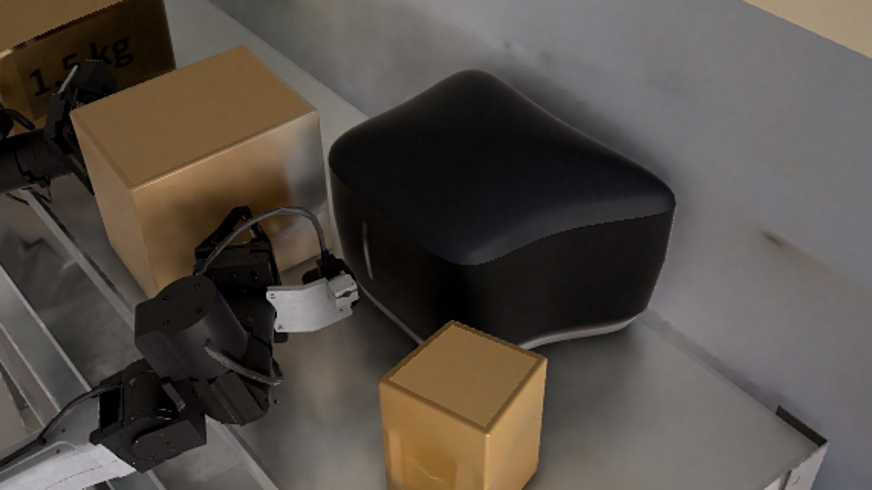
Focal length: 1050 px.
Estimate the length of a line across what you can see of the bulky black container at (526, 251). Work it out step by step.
Real span ≈ 31.2 cm
Edges: (338, 136), (635, 318)
Apparent span = √((635 − 338)² + (318 − 136)²) = 348 px
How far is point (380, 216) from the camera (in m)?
0.892
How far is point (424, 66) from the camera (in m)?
1.122
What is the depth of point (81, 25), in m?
1.192
